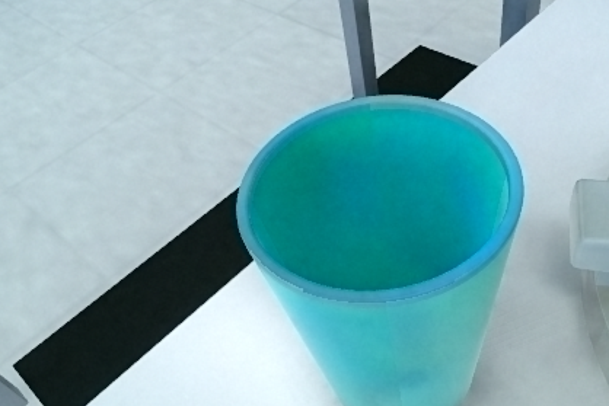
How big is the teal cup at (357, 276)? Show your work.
Physical size ≈ 4.8 cm
Endpoints: (327, 380), (411, 96)
Size in pixels = √((411 - 327)² + (380 - 96)²) = 296 px
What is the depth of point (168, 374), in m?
0.130
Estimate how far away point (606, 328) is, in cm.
11.2
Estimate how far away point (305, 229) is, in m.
0.103
